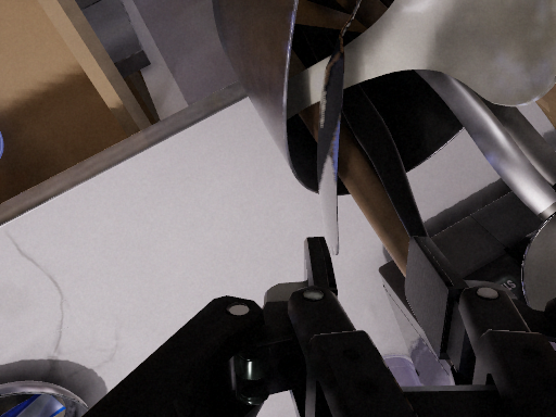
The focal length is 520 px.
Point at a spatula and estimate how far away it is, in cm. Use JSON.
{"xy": [333, 126], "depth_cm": 20.5}
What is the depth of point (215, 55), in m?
0.535
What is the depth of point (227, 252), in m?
0.452
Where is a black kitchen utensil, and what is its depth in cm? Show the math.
Position in the image: (388, 161)
Edge pixels: (375, 168), (399, 155)
Size in the image = √((399 − 375)² + (168 − 155)²) = 27 px
Physical size ≈ 1.3 cm
Distance = focal length × physical size / size in the image = 520 × 1.3 / 27 = 25.0 cm
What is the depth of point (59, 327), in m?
0.433
